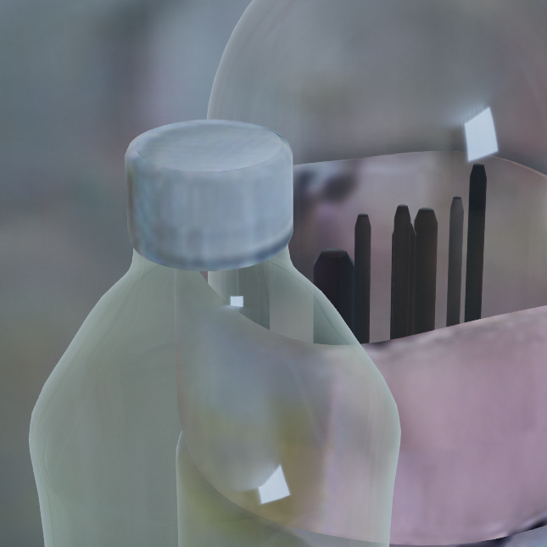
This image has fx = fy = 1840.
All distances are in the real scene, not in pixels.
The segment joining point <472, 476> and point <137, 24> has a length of 18.0 cm.
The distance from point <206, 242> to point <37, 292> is 24.3 cm.
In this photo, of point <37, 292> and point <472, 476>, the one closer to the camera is point <472, 476>.
